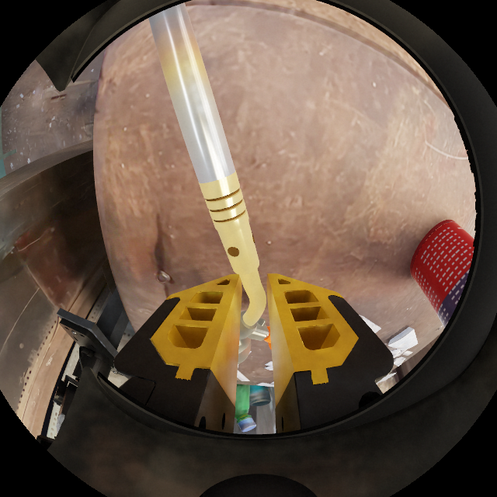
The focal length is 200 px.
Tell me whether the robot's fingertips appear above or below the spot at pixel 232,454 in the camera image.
above

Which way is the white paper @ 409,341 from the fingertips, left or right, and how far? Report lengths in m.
right by 0.229 metres

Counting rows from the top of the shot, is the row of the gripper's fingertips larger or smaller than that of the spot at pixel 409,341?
smaller

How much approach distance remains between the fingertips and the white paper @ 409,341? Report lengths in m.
0.013 metres

